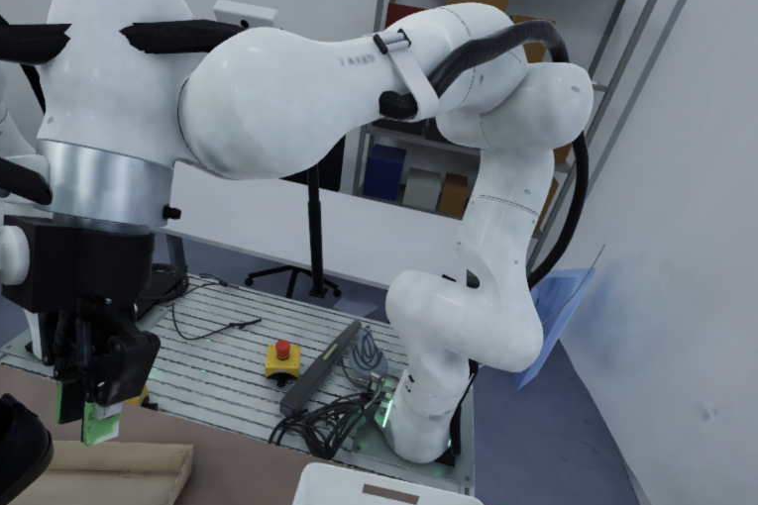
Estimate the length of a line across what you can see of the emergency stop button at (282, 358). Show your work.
Physical span: about 10.8 cm
Edges: (280, 387), (284, 339)
Span in the image = sqrt((284 - 280)^2 + (387 - 339)^2) = 48 px
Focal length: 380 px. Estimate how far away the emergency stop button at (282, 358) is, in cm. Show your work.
Distance = focal length * physical span / span in the image = 380 * 10.8 / 48 = 85.5 cm
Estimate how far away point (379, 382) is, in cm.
85.8
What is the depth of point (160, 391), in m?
0.835
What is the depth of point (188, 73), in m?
0.298
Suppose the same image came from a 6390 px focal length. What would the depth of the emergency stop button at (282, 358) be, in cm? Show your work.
Distance = focal length * physical span / span in the image = 6390 * 10.8 / 48 = 1437.8 cm
